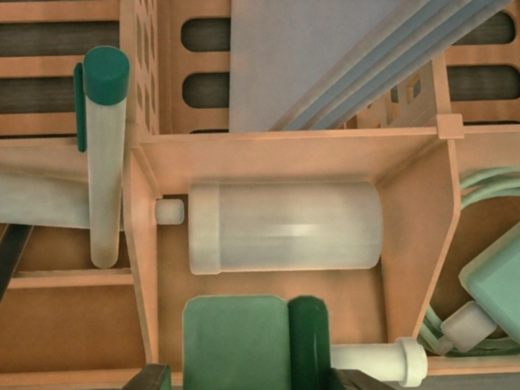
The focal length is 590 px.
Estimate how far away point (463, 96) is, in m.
0.243
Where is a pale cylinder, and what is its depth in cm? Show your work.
Pixel: (247, 212)
Edges: (188, 228), (382, 222)
Apparent size = sqrt((382 - 188)**2 + (228 - 222)**2) = 194 px
Physical size ~ 5.9 cm
Depth = focal length * physical size / apparent size = 590 * 5.9 / 194 = 17.9 cm
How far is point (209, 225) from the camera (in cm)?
17.7
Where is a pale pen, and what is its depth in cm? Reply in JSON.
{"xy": [105, 64], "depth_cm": 11.4}
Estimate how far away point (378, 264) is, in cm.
20.6
